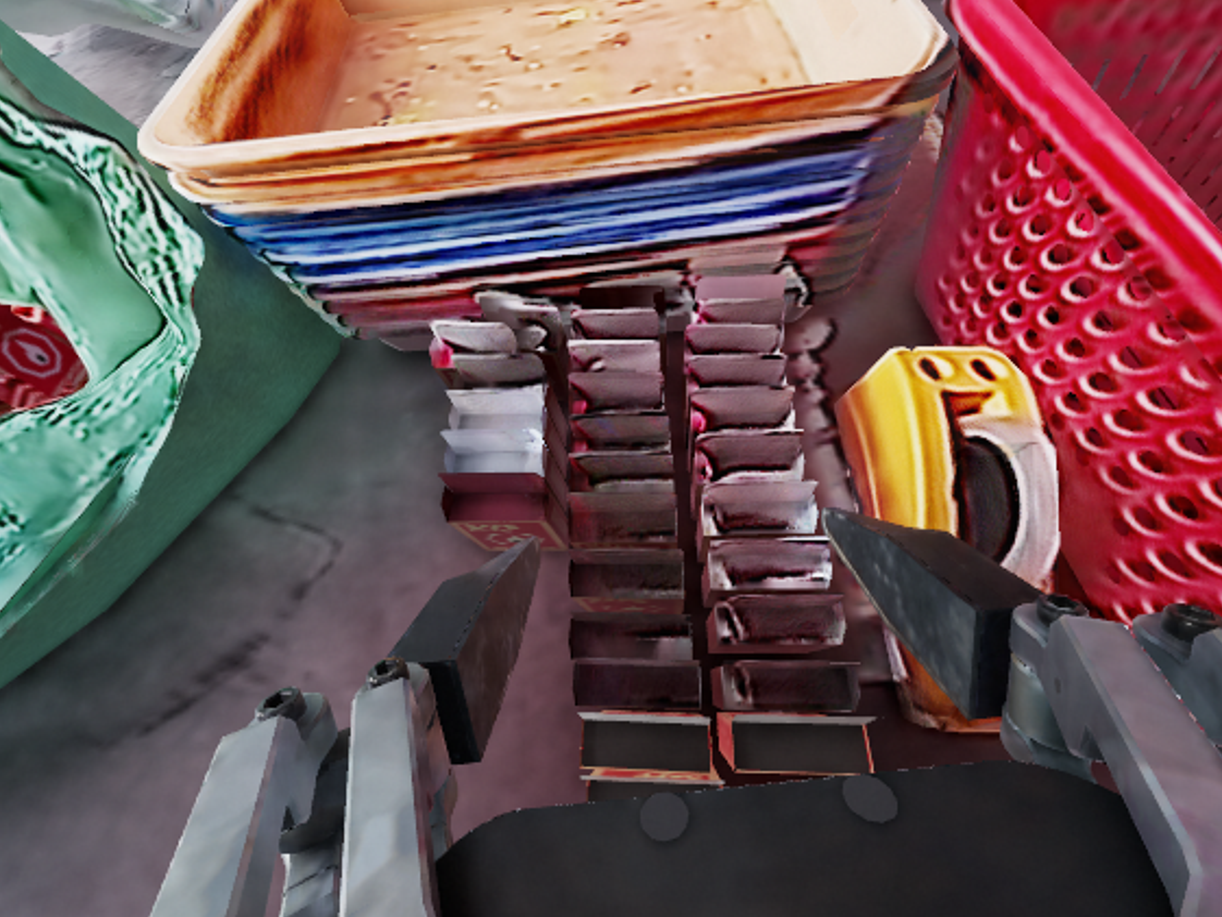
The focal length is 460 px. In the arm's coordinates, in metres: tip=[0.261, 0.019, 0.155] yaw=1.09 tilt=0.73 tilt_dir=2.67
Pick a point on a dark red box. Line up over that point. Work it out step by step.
Dark red box: at (752, 632)
Where the gripper would land: (675, 595)
Error right in the picture ≈ 0.038 m
Error up in the picture ≈ -0.022 m
Picture right, in the arm's axes = (cos(yaw), sin(yaw)) = (cos(1.09), sin(1.09)) = (0.462, 0.887)
Picture up, in the arm's axes = (-sin(yaw), cos(yaw)) = (-0.887, 0.462)
Move = error right * picture right + error up * picture up = 0.038 * (0.462, 0.887) + (-0.022) * (-0.887, 0.462) = (0.037, 0.024) m
Goal = tip + move = (0.261, 0.019) + (0.037, 0.024) = (0.298, 0.043) m
Distance to move = sqrt(0.037^2 + 0.024^2) = 0.044 m
Lined up before the move (within 0.02 m)? 0.044 >= 0.02, so no
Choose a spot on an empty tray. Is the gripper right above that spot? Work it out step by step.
Empty tray: at (878, 125)
Where the gripper would land: (675, 595)
Error right in the picture ≈ 0.123 m
Error up in the picture ≈ 0.190 m
Picture right, in the arm's axes = (cos(yaw), sin(yaw)) = (cos(1.09), sin(1.09)) = (0.462, 0.887)
Picture up, in the arm's axes = (-sin(yaw), cos(yaw)) = (-0.887, 0.462)
Move = error right * picture right + error up * picture up = 0.123 * (0.462, 0.887) + 0.190 * (-0.887, 0.462) = (-0.112, 0.197) m
Goal = tip + move = (0.261, 0.019) + (-0.112, 0.197) = (0.149, 0.216) m
Distance to move = sqrt((-0.112)^2 + 0.197^2) = 0.227 m
Lined up (within 0.02 m)? 0.227 >= 0.02, so no
